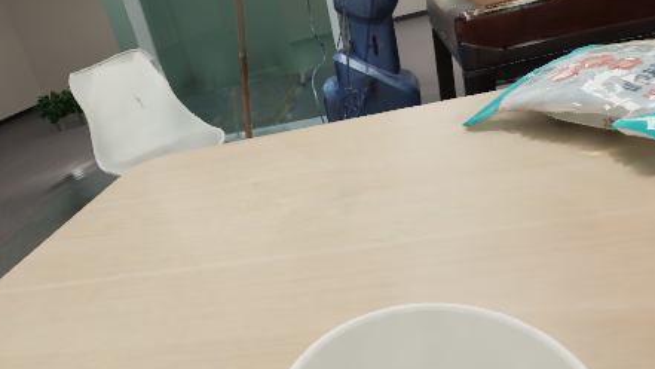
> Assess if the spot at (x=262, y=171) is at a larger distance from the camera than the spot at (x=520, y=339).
yes
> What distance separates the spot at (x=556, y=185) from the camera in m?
0.403 metres
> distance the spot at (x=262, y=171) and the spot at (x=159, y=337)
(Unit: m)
0.285 metres
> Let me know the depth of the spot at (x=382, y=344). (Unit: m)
0.147 metres
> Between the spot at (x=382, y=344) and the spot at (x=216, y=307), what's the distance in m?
0.220 metres
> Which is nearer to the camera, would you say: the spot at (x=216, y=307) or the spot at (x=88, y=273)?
the spot at (x=216, y=307)
